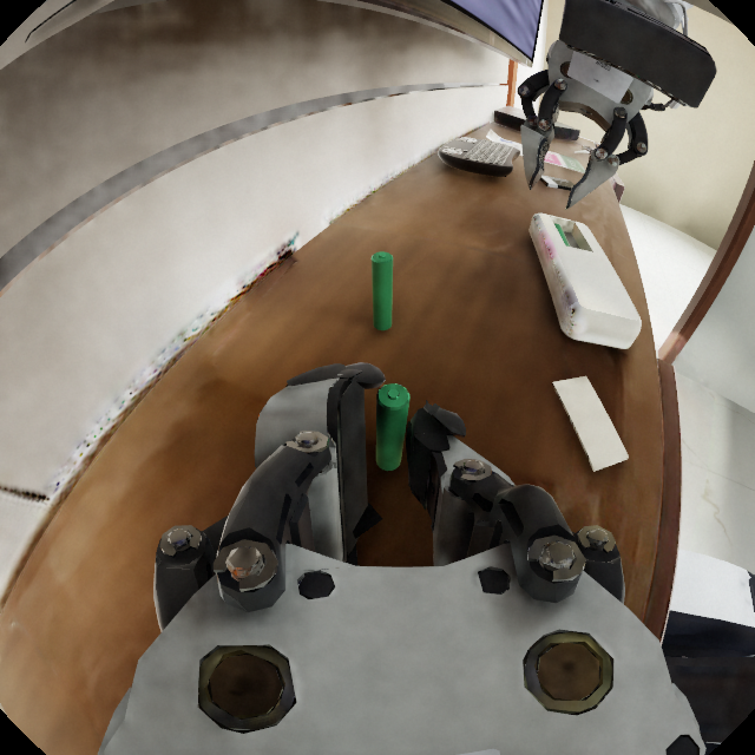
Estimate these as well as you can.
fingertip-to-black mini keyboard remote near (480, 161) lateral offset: right: 11 cm
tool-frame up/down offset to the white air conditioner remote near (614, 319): up: 4 cm
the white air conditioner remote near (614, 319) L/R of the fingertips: right
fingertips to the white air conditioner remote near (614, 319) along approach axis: 5 cm
